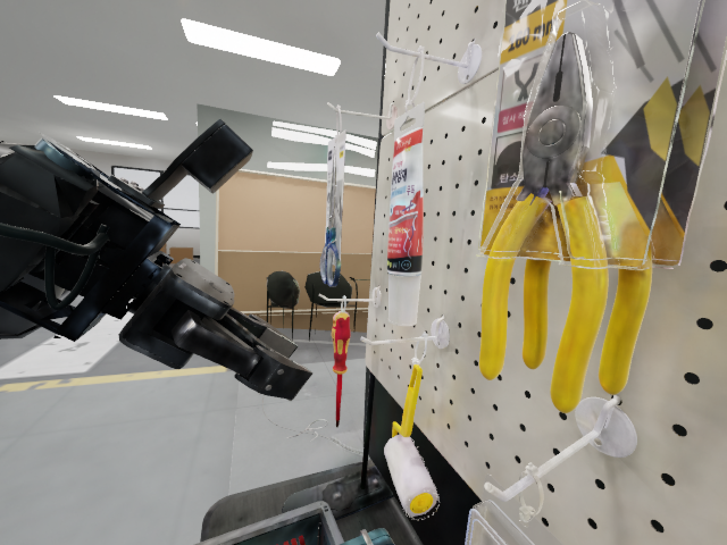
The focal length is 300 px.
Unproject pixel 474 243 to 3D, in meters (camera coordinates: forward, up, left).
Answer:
(0.299, 0.029, -0.109)

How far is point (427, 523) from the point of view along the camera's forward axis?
1.605 ft

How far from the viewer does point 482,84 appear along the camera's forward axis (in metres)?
0.292

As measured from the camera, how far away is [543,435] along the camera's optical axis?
230 millimetres

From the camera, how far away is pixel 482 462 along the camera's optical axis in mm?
288

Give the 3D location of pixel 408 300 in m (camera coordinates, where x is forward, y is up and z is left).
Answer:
(0.301, -0.028, -0.044)

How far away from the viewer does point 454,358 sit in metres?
0.325

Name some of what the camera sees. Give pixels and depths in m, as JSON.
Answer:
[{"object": "yellow handled pliers", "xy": [568, 190], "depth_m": 0.122}, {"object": "paint roller", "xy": [412, 476], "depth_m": 0.336}, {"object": "blue handled scissors", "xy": [334, 203], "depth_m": 0.441}]

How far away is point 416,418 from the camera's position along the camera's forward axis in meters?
0.397

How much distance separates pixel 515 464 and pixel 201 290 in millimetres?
283

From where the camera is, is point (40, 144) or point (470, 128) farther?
point (470, 128)

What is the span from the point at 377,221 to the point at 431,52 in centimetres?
23.9

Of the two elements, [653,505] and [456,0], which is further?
[456,0]

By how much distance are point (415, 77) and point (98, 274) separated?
417mm

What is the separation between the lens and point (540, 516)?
23.3cm

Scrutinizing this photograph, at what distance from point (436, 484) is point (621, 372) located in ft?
1.386

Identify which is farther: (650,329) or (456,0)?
(456,0)

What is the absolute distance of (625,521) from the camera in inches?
7.14
